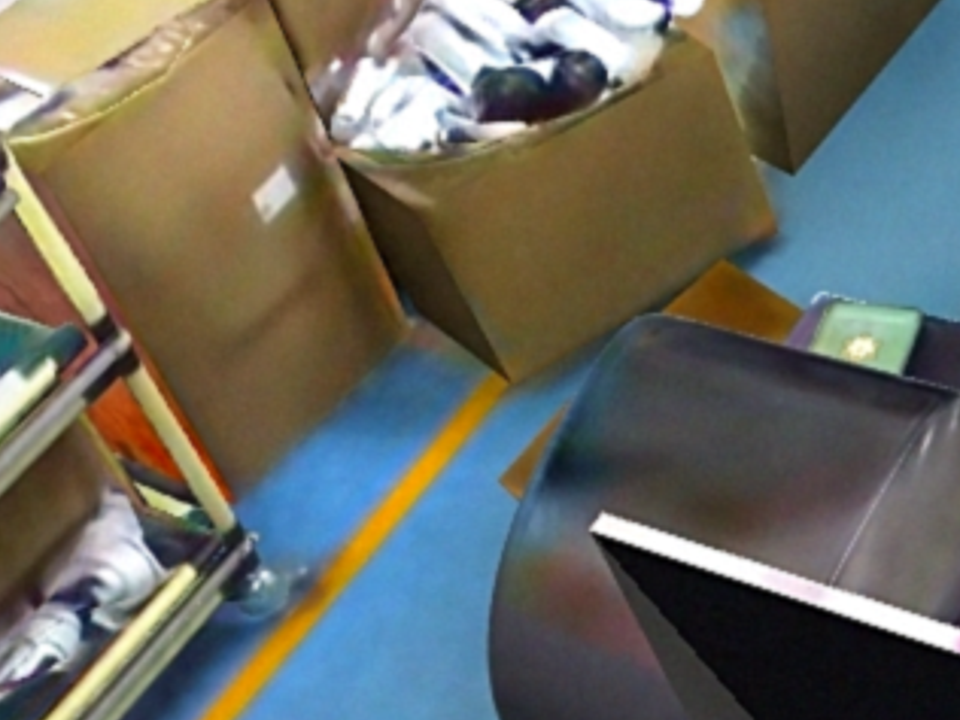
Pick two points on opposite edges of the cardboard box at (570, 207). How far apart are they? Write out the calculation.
True size ~ 54.2 cm
Edges: (395, 271), (747, 143)
Size in pixels = sqrt((747 - 395)**2 + (271 - 143)**2) = 375 px
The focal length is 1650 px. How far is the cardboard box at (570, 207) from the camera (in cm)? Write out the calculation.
Distance from the camera = focal length * true size / size in pixels = 1650 * 54.2 / 375 = 238.5 cm
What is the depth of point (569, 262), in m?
2.317
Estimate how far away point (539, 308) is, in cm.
233.4
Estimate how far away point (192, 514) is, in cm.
212.1
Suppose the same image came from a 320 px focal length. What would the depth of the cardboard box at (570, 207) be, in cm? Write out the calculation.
Distance from the camera = focal length * true size / size in pixels = 320 * 54.2 / 375 = 46.3 cm
